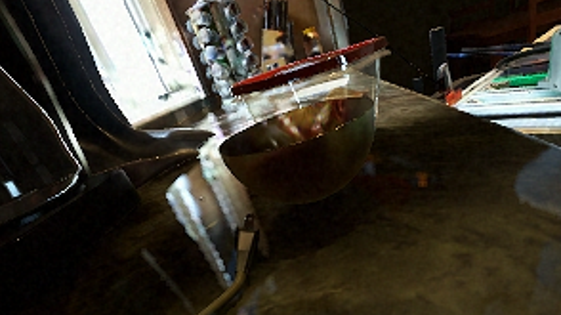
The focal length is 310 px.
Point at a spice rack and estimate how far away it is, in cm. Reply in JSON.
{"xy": [222, 58], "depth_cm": 114.5}
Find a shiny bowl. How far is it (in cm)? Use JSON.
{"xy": [329, 153], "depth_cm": 18.7}
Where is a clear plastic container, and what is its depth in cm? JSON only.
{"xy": [340, 83], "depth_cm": 27.4}
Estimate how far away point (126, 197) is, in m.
0.35
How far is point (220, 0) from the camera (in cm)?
107.0
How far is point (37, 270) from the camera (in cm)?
24.0
